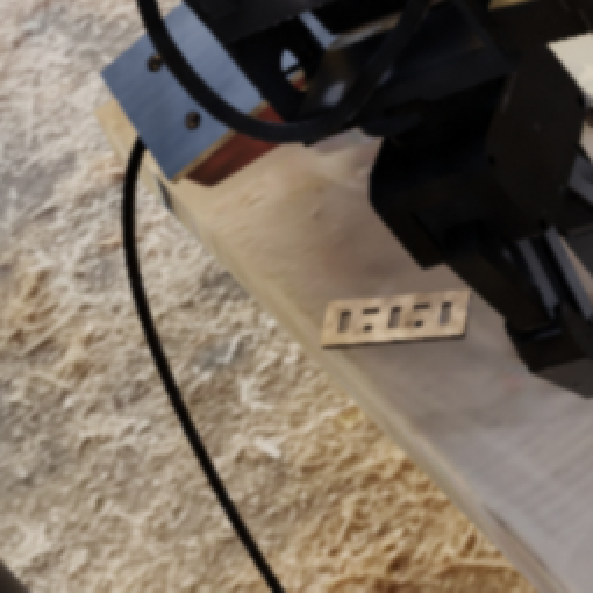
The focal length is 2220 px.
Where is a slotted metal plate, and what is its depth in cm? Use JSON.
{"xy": [405, 305], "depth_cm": 101.3}
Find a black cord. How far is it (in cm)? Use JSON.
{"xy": [205, 461], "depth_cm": 126.3}
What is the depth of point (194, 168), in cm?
105.6
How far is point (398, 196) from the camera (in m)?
0.805
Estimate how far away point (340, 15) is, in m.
0.839
